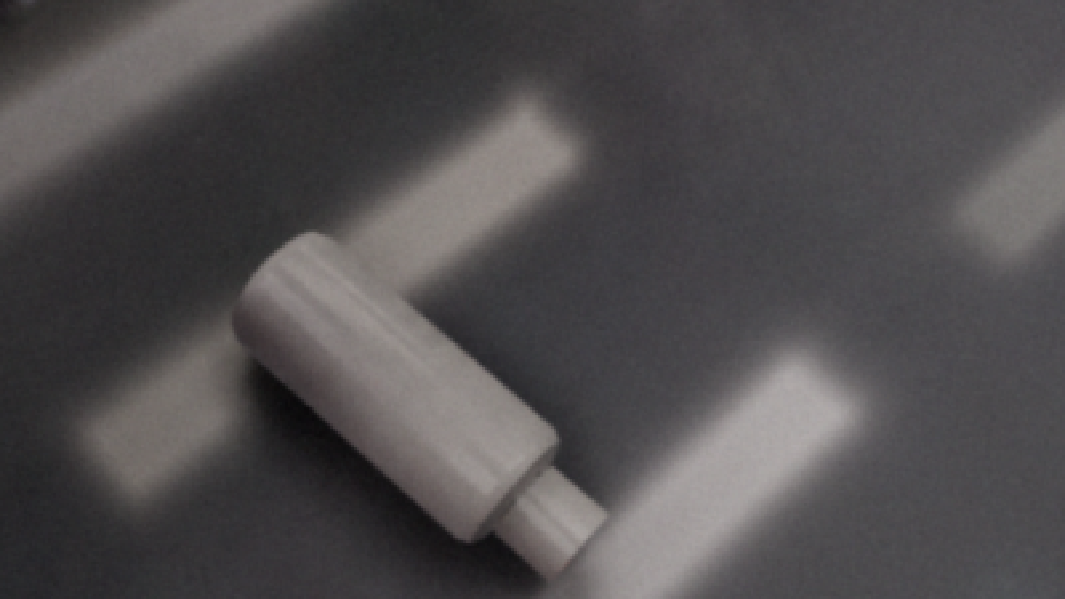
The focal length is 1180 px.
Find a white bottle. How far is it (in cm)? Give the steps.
Location: (387, 374)
Edges: (258, 271), (580, 548)
Apparent span = sqrt((580 - 258)**2 + (548 - 271)**2) = 425 px
Real span ~ 8.4 cm
Depth = focal length * real span / apparent span = 1180 * 8.4 / 425 = 23.3 cm
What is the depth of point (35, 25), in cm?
29.2
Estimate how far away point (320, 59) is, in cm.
29.4
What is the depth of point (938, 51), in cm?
31.1
